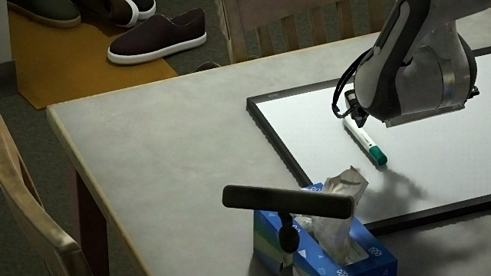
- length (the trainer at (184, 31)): 0.28m
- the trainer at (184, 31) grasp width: 0.11m
